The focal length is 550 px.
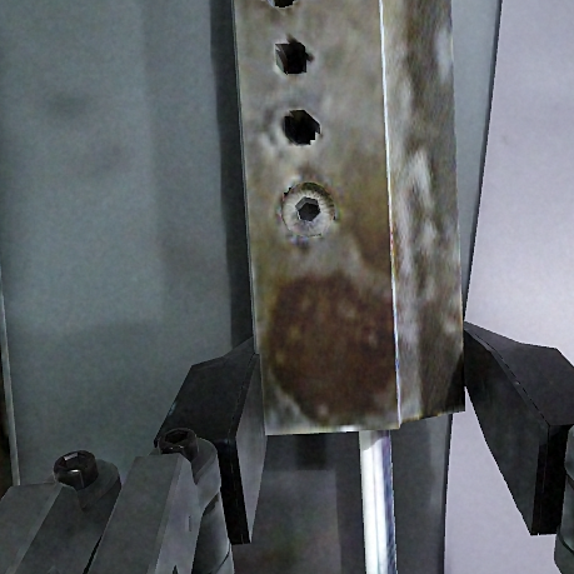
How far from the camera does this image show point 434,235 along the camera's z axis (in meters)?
0.116

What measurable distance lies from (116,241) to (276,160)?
0.062m

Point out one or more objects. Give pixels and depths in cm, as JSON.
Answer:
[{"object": "rusty perforated metal bar", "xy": [354, 50], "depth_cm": 10.8}]

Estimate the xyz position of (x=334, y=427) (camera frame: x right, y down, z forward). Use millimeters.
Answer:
(10, 29, 111)

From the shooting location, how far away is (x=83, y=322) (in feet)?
0.497

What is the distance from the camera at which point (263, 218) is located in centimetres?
11.0

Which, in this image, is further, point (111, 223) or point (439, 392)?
point (111, 223)

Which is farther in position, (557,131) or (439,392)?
(557,131)

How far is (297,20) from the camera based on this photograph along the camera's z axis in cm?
10.8

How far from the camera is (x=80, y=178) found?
0.150m

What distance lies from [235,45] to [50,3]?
6.9cm

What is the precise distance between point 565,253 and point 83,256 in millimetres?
136

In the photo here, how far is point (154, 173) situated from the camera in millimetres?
151

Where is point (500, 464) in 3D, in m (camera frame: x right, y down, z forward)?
(0.040, 0.033, 0.098)

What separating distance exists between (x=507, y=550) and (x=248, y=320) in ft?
0.339

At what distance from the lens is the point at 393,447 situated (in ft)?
0.514

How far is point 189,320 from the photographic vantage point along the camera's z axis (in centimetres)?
15.3
